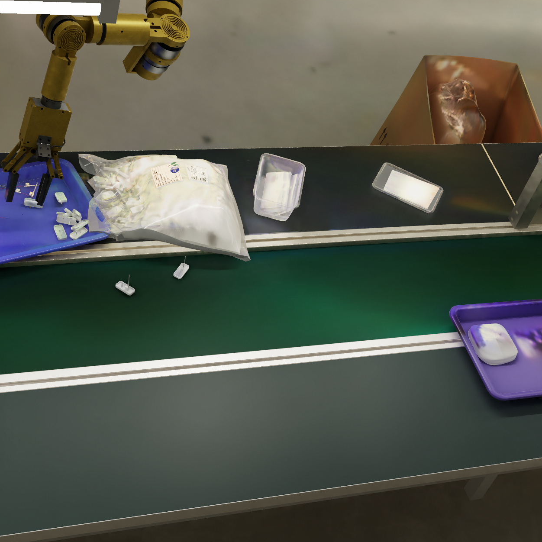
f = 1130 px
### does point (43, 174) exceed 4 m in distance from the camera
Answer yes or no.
no

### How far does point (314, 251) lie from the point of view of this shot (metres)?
I'd say 2.64 m.

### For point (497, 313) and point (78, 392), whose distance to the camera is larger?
Point (497, 313) is more distant.

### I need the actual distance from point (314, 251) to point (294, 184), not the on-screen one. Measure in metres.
Best guess: 0.18 m.

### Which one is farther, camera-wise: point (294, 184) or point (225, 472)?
It's point (294, 184).

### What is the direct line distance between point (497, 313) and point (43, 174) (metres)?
That's roughly 1.07 m.

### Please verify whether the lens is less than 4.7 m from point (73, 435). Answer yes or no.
yes

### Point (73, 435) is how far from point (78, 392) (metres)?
My estimate is 0.10 m.

